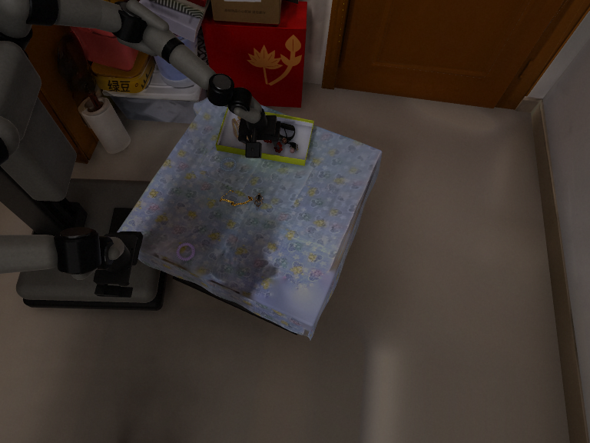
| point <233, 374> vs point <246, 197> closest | point <246, 197> |
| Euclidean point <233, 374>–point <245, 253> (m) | 0.56 |
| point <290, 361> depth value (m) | 1.63 |
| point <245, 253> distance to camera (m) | 1.27 |
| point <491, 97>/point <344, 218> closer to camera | point <344, 218> |
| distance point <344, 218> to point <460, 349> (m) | 0.75 |
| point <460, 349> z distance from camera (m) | 1.67 |
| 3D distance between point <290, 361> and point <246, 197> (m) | 0.65 |
